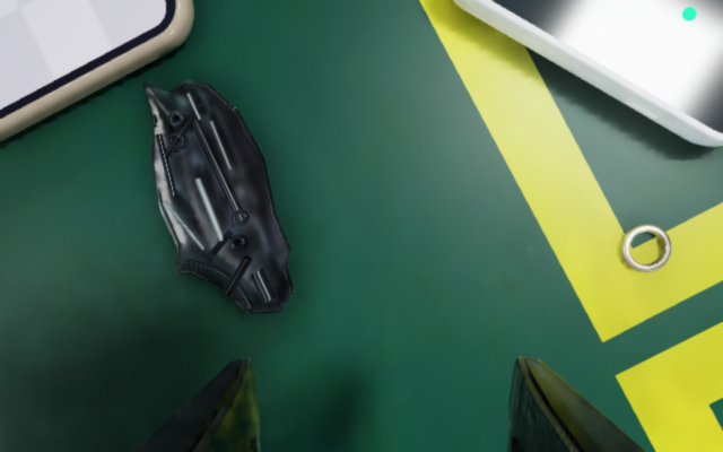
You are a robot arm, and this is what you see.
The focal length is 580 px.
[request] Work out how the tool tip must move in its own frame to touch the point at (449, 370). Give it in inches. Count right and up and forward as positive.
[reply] 0.9, -2.1, 2.5
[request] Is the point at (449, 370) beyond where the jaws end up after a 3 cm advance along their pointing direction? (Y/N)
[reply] Y.
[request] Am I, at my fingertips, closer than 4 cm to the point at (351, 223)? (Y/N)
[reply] N.
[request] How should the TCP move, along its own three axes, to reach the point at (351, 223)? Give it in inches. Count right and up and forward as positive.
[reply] -0.3, -0.6, 3.3
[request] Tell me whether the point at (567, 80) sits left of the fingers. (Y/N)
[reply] N.
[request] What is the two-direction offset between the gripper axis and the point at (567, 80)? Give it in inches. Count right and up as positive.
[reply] 2.3, 1.0
